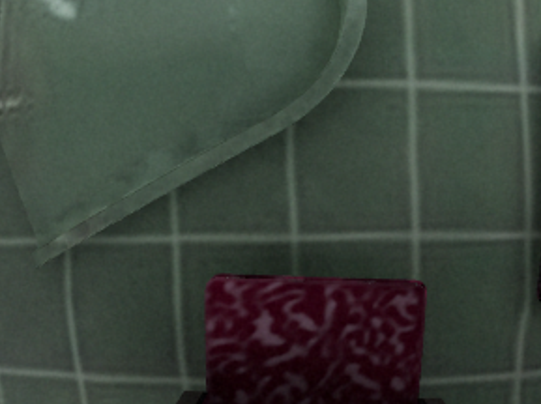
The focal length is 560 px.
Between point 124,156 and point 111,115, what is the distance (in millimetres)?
14

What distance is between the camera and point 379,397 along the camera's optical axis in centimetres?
13.9

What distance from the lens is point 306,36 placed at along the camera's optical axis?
0.169 m

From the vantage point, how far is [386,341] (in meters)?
0.139

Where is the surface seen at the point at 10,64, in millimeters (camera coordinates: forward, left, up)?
(177, 91, 49)

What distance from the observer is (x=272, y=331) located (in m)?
0.141

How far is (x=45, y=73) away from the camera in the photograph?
6.94 inches

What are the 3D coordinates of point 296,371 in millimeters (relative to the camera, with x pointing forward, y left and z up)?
(141, -7, -44)

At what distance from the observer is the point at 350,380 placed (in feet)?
0.459

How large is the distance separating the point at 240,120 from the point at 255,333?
6.6 cm

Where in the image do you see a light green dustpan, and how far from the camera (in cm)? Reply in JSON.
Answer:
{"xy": [98, 19], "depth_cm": 17.4}

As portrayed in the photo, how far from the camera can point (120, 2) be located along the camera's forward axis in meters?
0.174

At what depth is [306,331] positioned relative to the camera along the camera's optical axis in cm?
14.0

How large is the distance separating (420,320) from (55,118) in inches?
5.15
